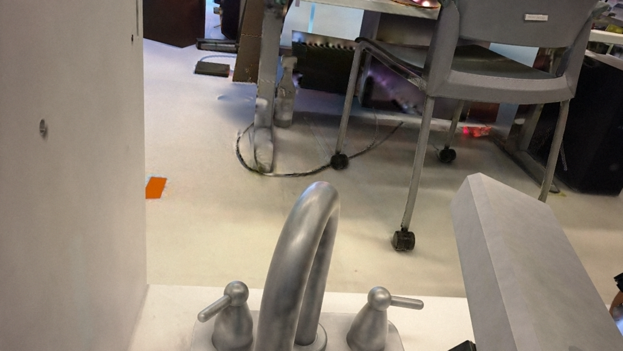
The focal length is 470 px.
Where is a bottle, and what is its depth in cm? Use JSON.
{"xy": [282, 107], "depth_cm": 182.7}
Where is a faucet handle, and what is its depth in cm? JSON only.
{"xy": [223, 336], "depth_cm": 31.8}
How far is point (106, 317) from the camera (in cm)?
26.4
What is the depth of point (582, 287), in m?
0.145
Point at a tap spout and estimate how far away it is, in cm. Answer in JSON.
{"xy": [309, 213], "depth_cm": 22.5}
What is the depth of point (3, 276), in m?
0.137
